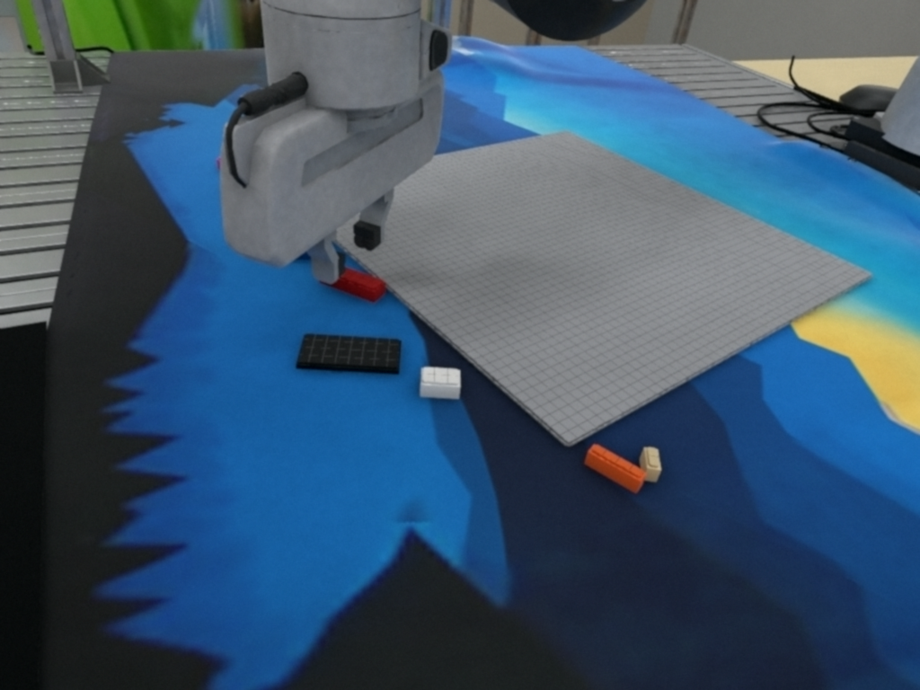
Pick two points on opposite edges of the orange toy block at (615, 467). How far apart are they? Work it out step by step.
Real span ≈ 3.3 cm
Opposite edges: (587, 451), (642, 483)
Span in pixels = √((642 - 587)² + (483 - 451)²) = 64 px
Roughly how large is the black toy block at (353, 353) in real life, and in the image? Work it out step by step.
Real span ≈ 6.4 cm
Opposite edges: (299, 350), (400, 356)
Span in pixels = √((400 - 299)² + (356 - 350)²) = 101 px
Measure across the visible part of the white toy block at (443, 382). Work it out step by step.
Real span ≈ 2.4 cm
Opposite edges: (420, 381), (459, 384)
Span in pixels = √((459 - 420)² + (384 - 381)²) = 39 px
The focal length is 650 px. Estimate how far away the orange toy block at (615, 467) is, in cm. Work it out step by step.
Distance from the camera = focal length × real span / span in pixels = 650 × 3.3 / 64 = 33.5 cm
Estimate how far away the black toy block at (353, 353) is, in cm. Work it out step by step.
Distance from the camera = focal length × real span / span in pixels = 650 × 6.4 / 101 = 41.2 cm
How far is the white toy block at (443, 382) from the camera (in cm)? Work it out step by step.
Distance from the camera = focal length × real span / span in pixels = 650 × 2.4 / 39 = 40.0 cm
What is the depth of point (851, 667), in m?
0.282
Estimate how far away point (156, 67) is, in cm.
85.2
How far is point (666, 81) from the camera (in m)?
1.058
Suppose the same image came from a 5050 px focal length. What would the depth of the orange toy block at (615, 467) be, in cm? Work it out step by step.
Distance from the camera = focal length × real span / span in pixels = 5050 × 3.3 / 64 = 260.4 cm
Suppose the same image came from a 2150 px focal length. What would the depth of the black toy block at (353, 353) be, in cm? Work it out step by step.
Distance from the camera = focal length × real span / span in pixels = 2150 × 6.4 / 101 = 136.2 cm
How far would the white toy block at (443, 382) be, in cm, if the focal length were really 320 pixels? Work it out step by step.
Distance from the camera = focal length × real span / span in pixels = 320 × 2.4 / 39 = 19.7 cm
